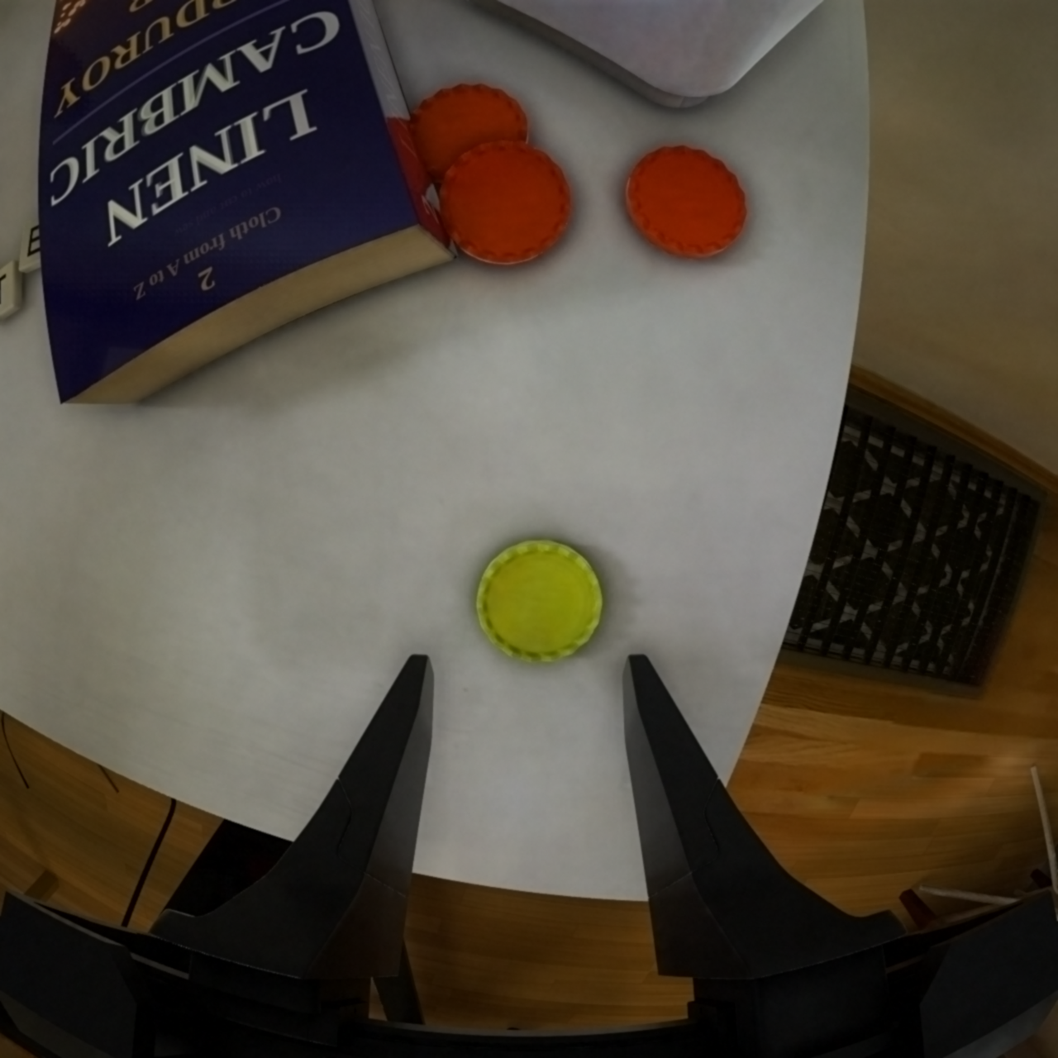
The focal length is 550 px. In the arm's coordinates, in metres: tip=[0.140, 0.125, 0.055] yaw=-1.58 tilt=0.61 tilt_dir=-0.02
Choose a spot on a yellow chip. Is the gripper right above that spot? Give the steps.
Yellow chip: pixel (530, 584)
Where the gripper would land: (527, 634)
Error right in the image ≈ 0.001 m
Error up in the image ≈ 0.014 m
Image right, in the arm's axes = (cos(yaw), sin(yaw)) = (cos(-1.58), sin(-1.58)) = (-0.009, -1.000)
Image up, in the arm's axes = (-sin(yaw), cos(yaw)) = (1.000, -0.009)
Move = error right * image right + error up * image up = 0.001 * (-0.009, -1.000) + 0.014 * (1.000, -0.009) = (0.014, -0.001) m
New position = tip + move = (0.140, 0.125) + (0.014, -0.001) = (0.154, 0.124) m
Distance to move = sqrt(0.014^2 + (-0.001)^2) = 0.014 m
Lined up (within 0.02 m)? 0.014 < 0.02, so yes
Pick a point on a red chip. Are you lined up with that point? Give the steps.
Red chip: pixel (493, 221)
Where the gripper would land: (527, 634)
Error right in the image ≈ -0.009 m
Error up in the image ≈ 0.105 m
Image right, in the arm's axes = (cos(yaw), sin(yaw)) = (cos(-1.58), sin(-1.58)) = (-0.009, -1.000)
Image up, in the arm's axes = (-sin(yaw), cos(yaw)) = (1.000, -0.009)
Move = error right * image right + error up * image up = -0.009 * (-0.009, -1.000) + 0.105 * (1.000, -0.009) = (0.105, 0.008) m
New position = tip + move = (0.140, 0.125) + (0.105, 0.008) = (0.245, 0.133) m
Distance to move = sqrt(0.105^2 + 0.008^2) = 0.105 m
Lined up (within 0.02 m)? 0.105 >= 0.02, so no
